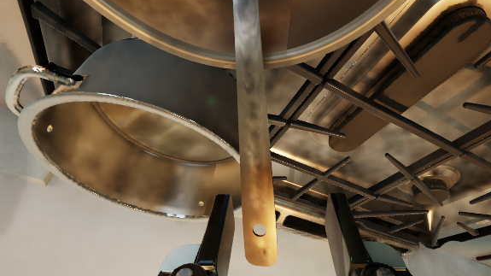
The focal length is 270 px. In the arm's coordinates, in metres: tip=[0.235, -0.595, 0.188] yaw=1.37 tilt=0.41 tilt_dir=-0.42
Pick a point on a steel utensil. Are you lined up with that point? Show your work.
Steel utensil: pixel (261, 193)
Where the gripper would land: above the picture
Offset right in the picture ~ -0.012 m
Offset up in the picture ~ -0.016 m
Picture right, in the arm's axes = (cos(yaw), sin(yaw)) = (cos(1.37), sin(1.37)) = (0.199, 0.980)
Picture up, in the arm's axes = (-sin(yaw), cos(yaw)) = (-0.980, 0.199)
Move = offset right * picture right + offset up * picture up = -0.012 * (0.199, 0.980) + (-0.016) * (-0.980, 0.199) = (0.013, -0.015) m
Target = tip + move = (0.235, -0.595) + (0.013, -0.015) = (0.248, -0.610) m
Length of the move = sqrt(0.013**2 + (-0.015)**2) = 0.01985 m
Lined up (within 0.02 m)? 0.01985 < 0.02, so yes
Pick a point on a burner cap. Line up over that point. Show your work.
Burner cap: pixel (445, 47)
Where the gripper would land: above the picture
Offset right in the picture ~ 0.149 m
Offset up in the picture ~ -0.036 m
Picture right, in the arm's axes = (cos(yaw), sin(yaw)) = (cos(1.37), sin(1.37)) = (0.199, 0.980)
Picture up, in the arm's axes = (-sin(yaw), cos(yaw)) = (-0.980, 0.199)
Move = offset right * picture right + offset up * picture up = 0.149 * (0.199, 0.980) + (-0.036) * (-0.980, 0.199) = (0.065, 0.139) m
Target = tip + move = (0.235, -0.595) + (0.065, 0.139) = (0.300, -0.456) m
Length of the move = sqrt(0.065**2 + 0.139**2) = 0.153 m
Lined up to begin with (within 0.02 m)? 0.153 >= 0.02, so no
